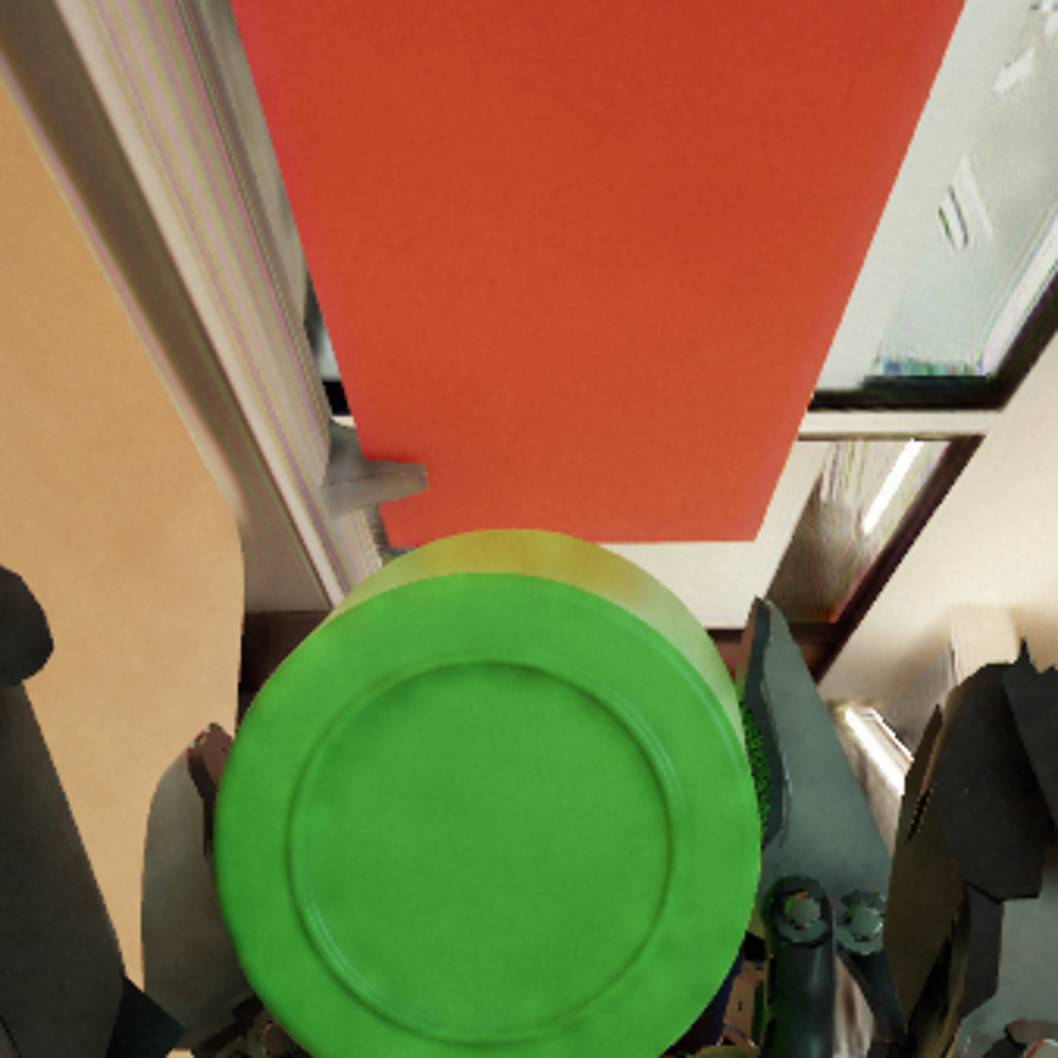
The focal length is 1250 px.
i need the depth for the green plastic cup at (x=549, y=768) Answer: 12.1 cm
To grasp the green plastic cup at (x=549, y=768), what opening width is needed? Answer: 6.6 cm
